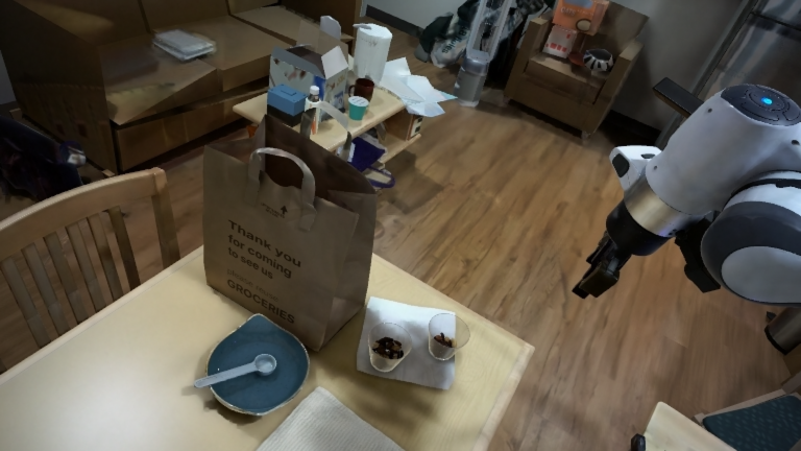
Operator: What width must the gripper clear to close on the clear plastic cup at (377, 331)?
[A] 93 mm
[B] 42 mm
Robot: A
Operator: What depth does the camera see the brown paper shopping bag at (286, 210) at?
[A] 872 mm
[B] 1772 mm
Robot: A
